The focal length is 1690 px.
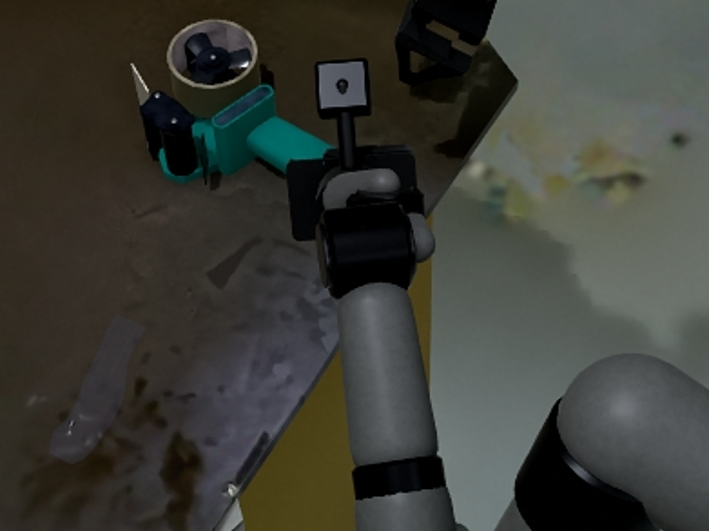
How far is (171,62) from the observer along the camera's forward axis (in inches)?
62.51

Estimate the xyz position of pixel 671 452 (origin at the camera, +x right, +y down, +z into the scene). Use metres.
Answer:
(0.170, 0.100, 0.897)

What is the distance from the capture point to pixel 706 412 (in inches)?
35.81

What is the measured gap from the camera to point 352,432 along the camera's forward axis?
3.794ft

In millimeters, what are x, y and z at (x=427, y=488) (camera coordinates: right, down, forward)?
(49, 151, 1137)

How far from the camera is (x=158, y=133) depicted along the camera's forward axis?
5.199 feet

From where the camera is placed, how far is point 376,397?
3.756ft

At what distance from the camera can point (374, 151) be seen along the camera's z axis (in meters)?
1.347

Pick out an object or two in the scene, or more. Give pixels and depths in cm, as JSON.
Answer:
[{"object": "clear tape strip", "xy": [97, 421], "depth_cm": 145.3}, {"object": "teal tape dispenser", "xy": [194, 136], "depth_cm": 161.1}]

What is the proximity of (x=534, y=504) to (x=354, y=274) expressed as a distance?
0.874ft

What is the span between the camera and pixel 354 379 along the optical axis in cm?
115.5

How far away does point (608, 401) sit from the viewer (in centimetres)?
90.4

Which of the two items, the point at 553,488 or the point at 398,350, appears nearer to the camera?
the point at 553,488

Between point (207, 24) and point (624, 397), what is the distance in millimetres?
825

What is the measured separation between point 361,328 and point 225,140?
44.7 cm

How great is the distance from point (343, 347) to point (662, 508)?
0.319 m
